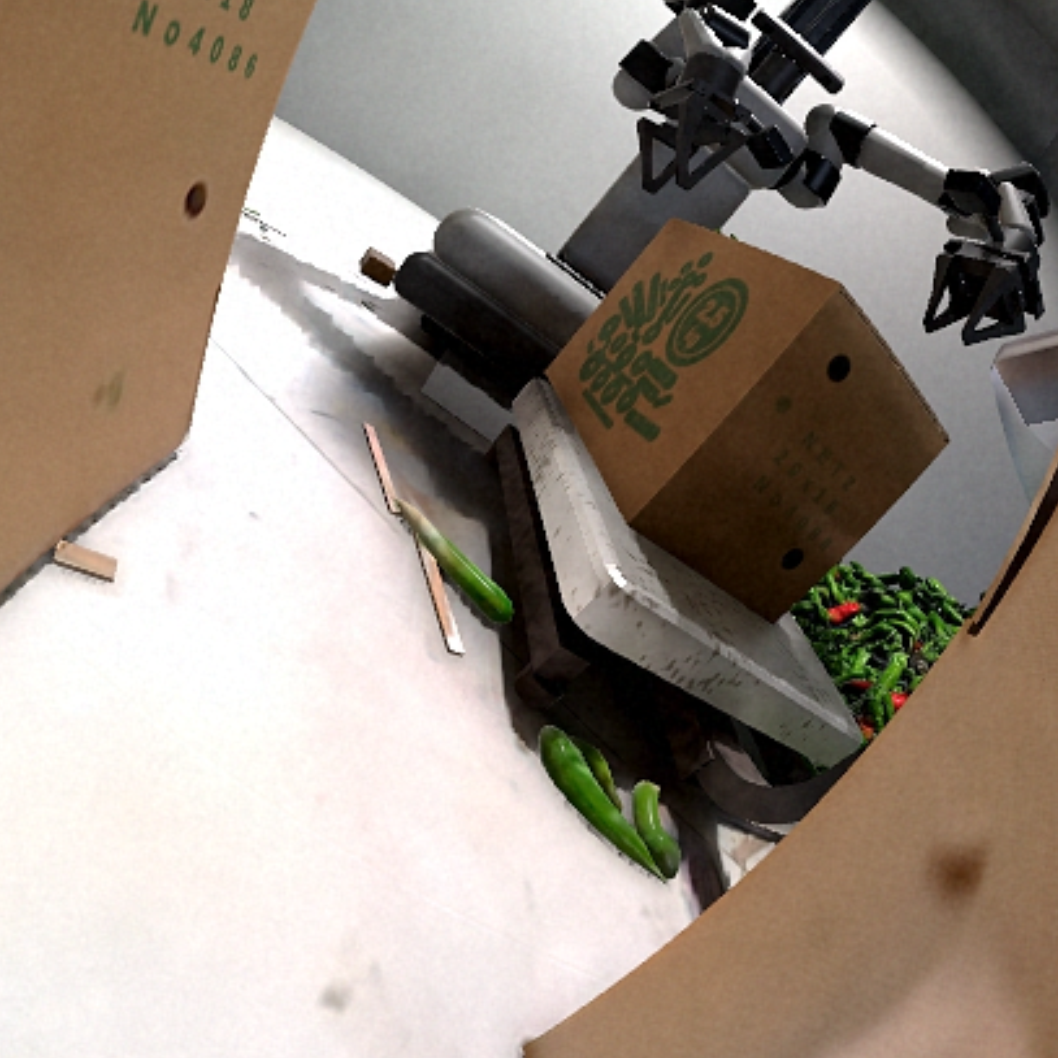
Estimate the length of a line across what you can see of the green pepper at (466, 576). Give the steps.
True size ≈ 11.0 cm
Endpoints: (397, 507), (511, 621)
Size in pixels = √((511 - 397)² + (621 - 507)²) = 161 px
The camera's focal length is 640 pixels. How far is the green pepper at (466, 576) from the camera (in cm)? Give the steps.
Depth = focal length · true size / size in pixels = 640 · 11.0 / 161 = 43.7 cm
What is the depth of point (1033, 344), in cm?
18.1
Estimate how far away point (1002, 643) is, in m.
0.133
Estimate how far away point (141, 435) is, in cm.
27.1
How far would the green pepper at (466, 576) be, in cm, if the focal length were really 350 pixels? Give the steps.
Depth = focal length · true size / size in pixels = 350 · 11.0 / 161 = 23.9 cm
